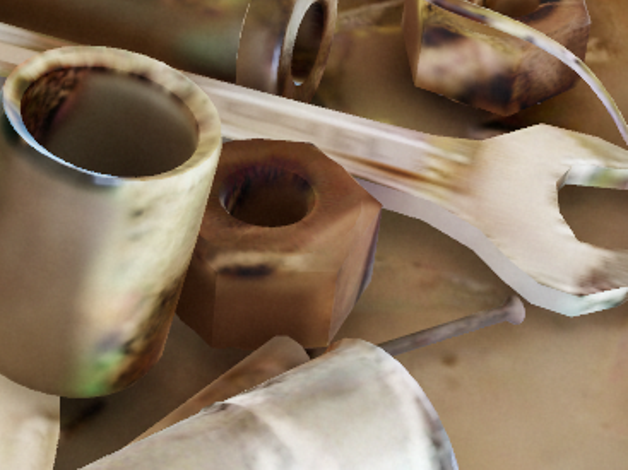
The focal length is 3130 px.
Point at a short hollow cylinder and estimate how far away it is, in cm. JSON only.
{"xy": [59, 146], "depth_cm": 41.1}
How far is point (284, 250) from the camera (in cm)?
40.9
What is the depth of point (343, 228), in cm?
41.3
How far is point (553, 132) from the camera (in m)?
0.449
